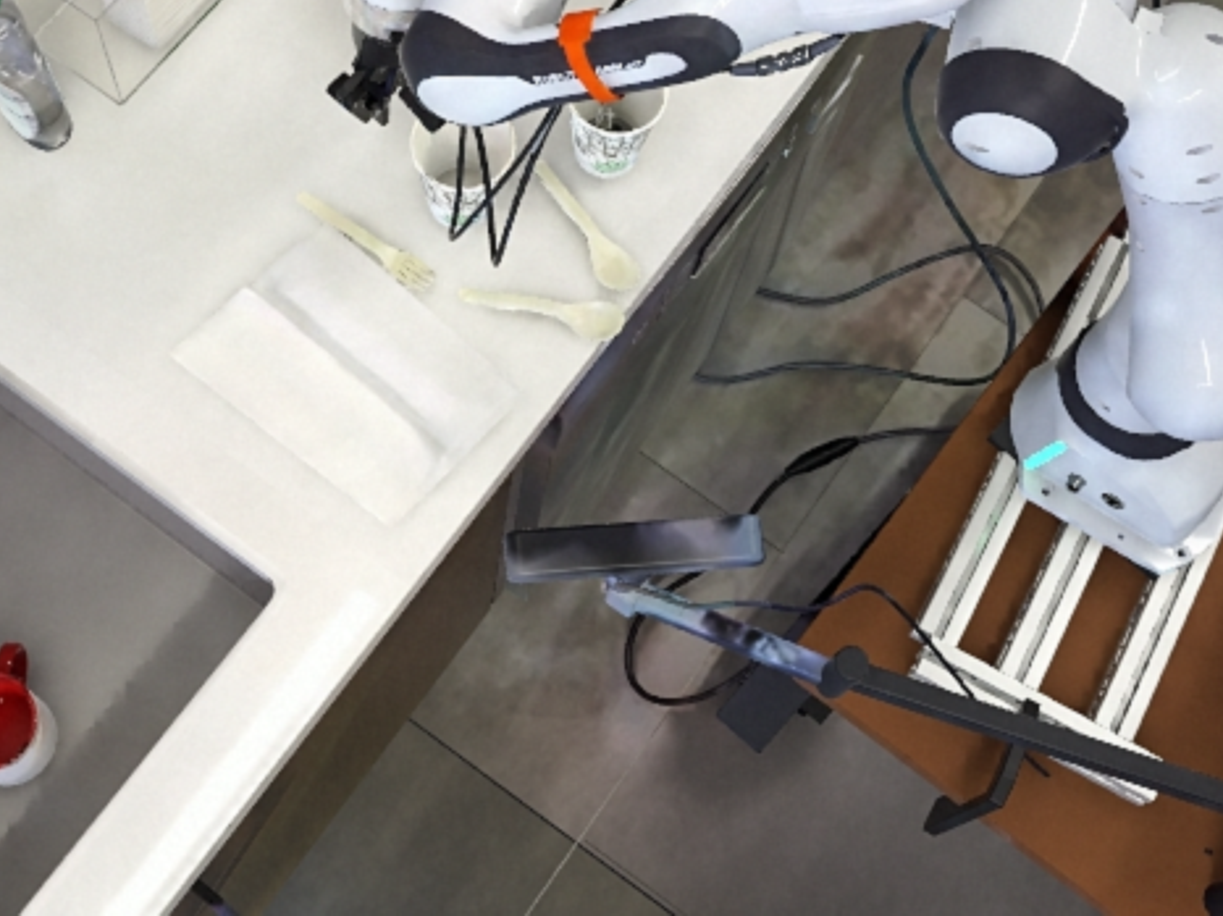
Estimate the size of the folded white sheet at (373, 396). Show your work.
True size: about 24.2 cm
Edge pixels: (246, 286), (453, 465)
Size in pixels = sqrt((453 - 246)^2 + (465 - 286)^2) = 274 px
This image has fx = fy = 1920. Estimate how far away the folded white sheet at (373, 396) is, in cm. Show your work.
Distance = focal length * true size / size in pixels = 1920 * 24.2 / 274 = 169.6 cm
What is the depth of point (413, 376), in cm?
165.9
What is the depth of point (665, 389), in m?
2.31
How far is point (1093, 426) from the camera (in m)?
1.65
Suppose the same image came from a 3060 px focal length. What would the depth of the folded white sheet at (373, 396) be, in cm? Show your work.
Distance = focal length * true size / size in pixels = 3060 * 24.2 / 274 = 270.3 cm
